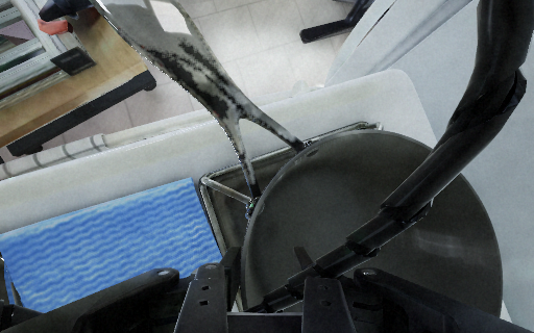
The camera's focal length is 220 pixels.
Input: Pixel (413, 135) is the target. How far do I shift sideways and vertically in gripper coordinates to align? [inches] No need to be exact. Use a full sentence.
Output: To line the gripper up with pixel (413, 135) in its own frame, it should move 7 inches to the right and 4 inches up.
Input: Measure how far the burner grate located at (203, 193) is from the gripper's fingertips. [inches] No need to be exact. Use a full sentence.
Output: From the fingertips, the distance to the burner grate located at (203, 193) comes to 5 inches.
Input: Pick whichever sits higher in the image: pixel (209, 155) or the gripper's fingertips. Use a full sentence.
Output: Pixel (209, 155) is higher in the image.
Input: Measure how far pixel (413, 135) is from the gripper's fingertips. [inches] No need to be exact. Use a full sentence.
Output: From the fingertips, the distance to pixel (413, 135) comes to 10 inches.
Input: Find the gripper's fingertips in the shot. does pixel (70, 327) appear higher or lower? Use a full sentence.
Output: Pixel (70, 327) is lower in the shot.
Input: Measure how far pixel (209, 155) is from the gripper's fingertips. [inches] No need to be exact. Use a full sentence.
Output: From the fingertips, the distance to pixel (209, 155) comes to 5 inches.
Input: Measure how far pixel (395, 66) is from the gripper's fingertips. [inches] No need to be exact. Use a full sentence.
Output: From the fingertips, the distance to pixel (395, 66) comes to 14 inches.
